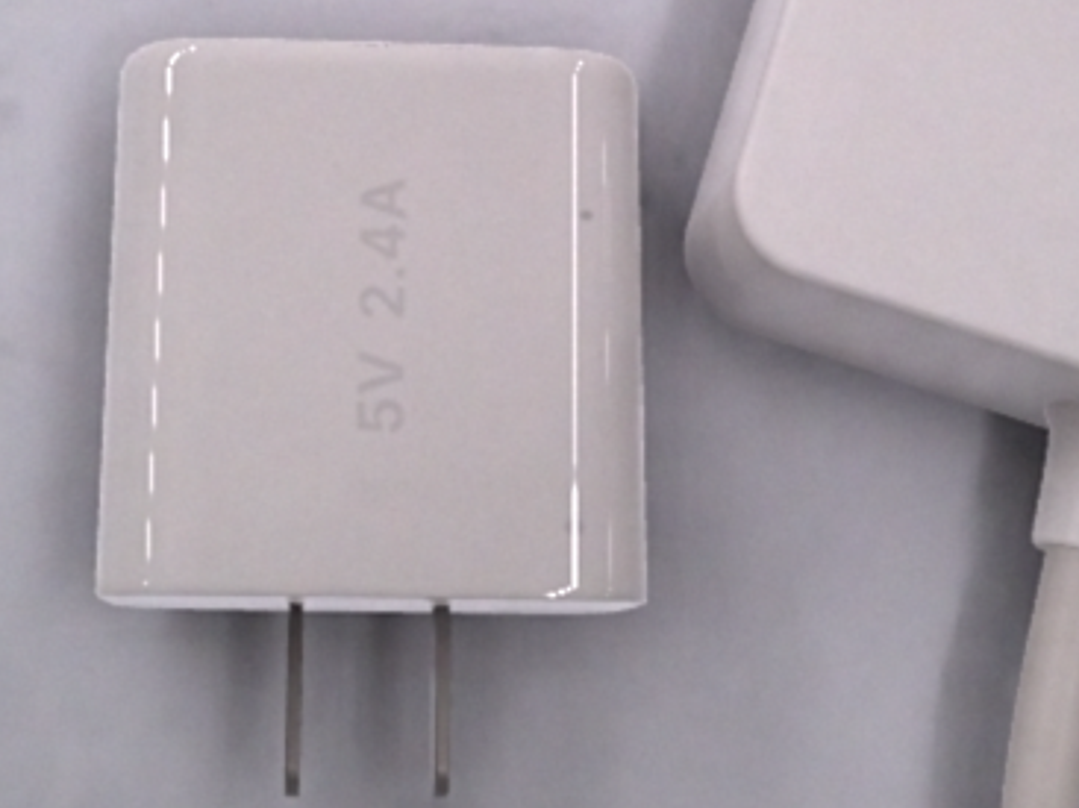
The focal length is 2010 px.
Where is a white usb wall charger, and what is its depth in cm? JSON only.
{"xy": [304, 215], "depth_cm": 17.6}
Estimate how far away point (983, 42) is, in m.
0.185
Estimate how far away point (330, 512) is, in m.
0.169
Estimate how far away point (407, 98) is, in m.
0.179
